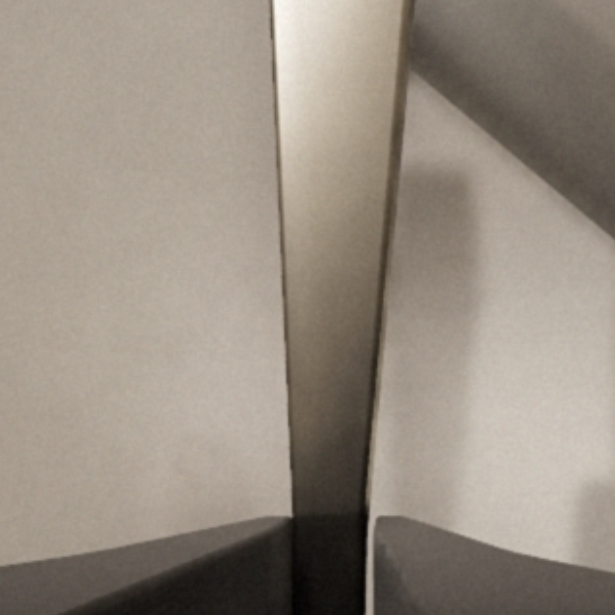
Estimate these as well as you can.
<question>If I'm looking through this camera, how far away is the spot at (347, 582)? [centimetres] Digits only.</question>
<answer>7.7</answer>
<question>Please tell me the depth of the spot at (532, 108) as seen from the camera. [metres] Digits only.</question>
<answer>0.122</answer>
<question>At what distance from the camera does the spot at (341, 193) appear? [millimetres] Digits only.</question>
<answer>72</answer>
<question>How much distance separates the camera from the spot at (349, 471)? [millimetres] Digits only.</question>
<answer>76</answer>
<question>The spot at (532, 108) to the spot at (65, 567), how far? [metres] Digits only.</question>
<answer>0.094</answer>
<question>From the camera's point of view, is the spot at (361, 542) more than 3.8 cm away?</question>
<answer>Yes</answer>
